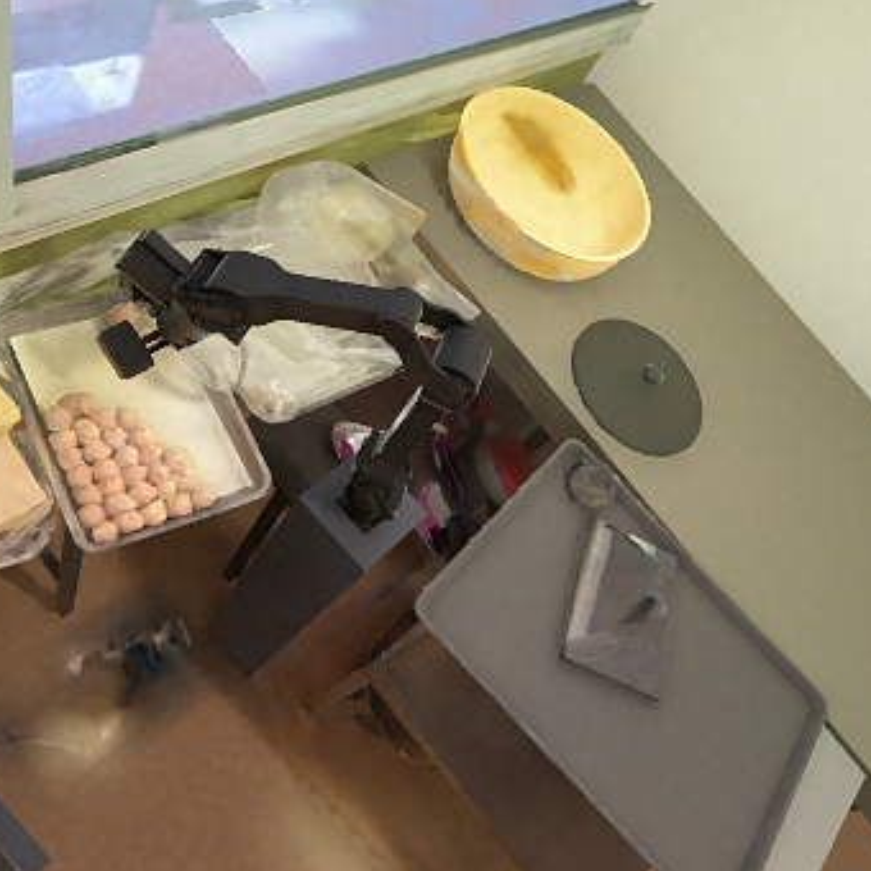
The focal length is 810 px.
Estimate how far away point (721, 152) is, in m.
1.721
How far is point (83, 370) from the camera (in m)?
1.059
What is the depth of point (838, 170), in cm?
158.4
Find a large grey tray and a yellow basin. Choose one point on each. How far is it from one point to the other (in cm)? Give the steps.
Large grey tray: at (700, 782), depth ~ 114.3 cm
Yellow basin: at (511, 137), depth ~ 159.2 cm
Gap across the image ~ 111.3 cm
Depth gap = 159.2 - 114.3 = 44.9 cm
Total distance = sqrt(gap across the image**2 + depth gap**2) = sqrt(111.3**2 + 44.9**2) = 120.0 cm
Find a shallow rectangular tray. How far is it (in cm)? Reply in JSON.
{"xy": [260, 488], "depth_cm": 106.8}
